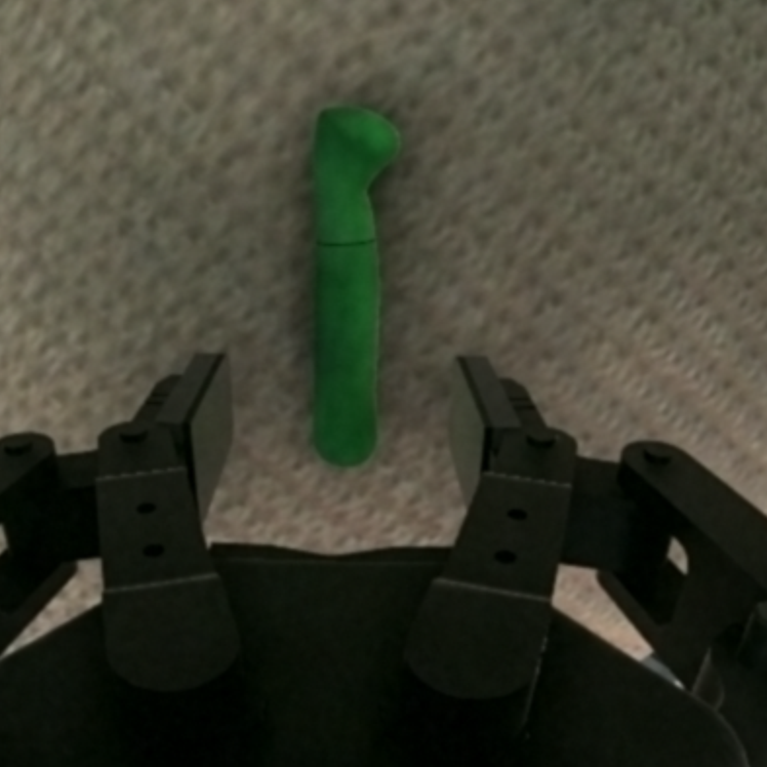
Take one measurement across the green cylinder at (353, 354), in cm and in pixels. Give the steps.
Actual size ≈ 1.4 cm
Endpoints: (314, 354), (376, 354)
Size in pixels = 376 - 314 = 62 px
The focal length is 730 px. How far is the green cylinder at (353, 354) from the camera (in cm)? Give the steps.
Distance = focal length * actual size / size in pixels = 730 * 1.4 / 62 = 16.5 cm
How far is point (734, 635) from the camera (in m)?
0.076
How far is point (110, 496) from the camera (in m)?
0.086
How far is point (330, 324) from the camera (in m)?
0.154
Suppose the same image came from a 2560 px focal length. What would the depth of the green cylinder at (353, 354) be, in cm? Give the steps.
Distance = focal length * actual size / size in pixels = 2560 * 1.4 / 62 = 57.8 cm
